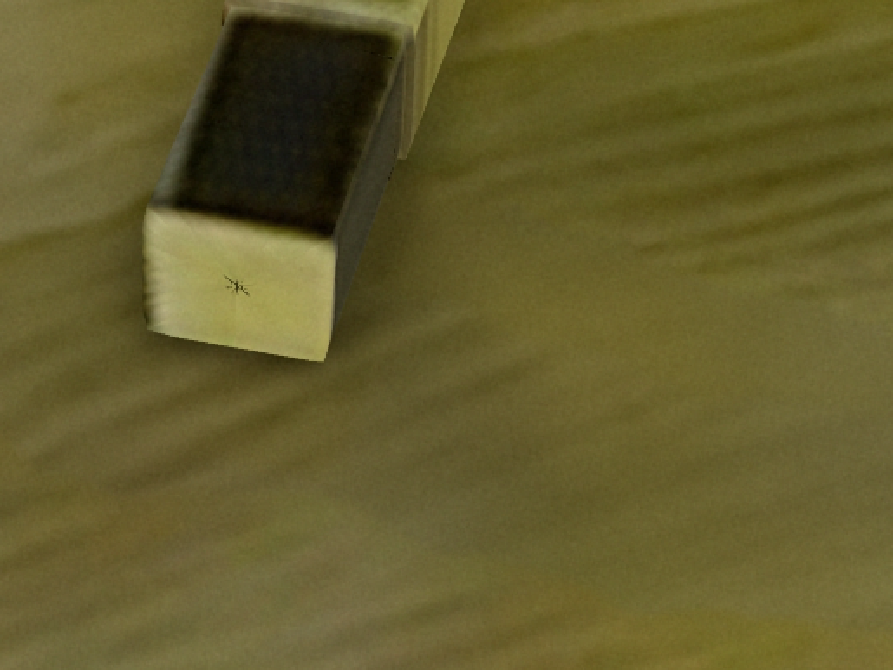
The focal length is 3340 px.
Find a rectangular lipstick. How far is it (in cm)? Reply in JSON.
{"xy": [255, 273], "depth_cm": 34.5}
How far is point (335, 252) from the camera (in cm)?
34.1
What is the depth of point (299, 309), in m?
0.347
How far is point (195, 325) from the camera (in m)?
0.353
